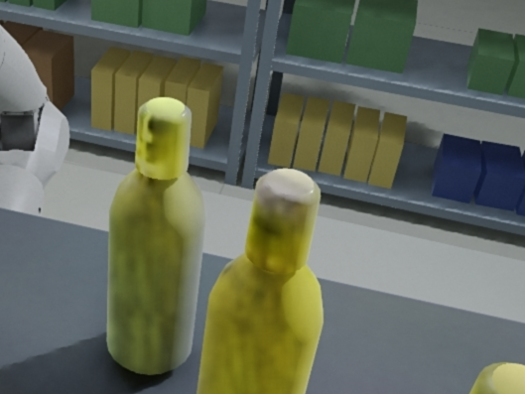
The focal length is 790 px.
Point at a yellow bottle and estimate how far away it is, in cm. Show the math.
Position in the image: (171, 220)
Edge pixels: (109, 230), (204, 241)
Size in pixels = √((204 − 109)² + (241 − 230)²) = 96 px
Real size ≈ 3.6 cm
Depth = focal length × real size / size in pixels = 790 × 3.6 / 96 = 29.6 cm
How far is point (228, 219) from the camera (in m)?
2.486
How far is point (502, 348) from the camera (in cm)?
36.0
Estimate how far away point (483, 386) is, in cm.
17.6
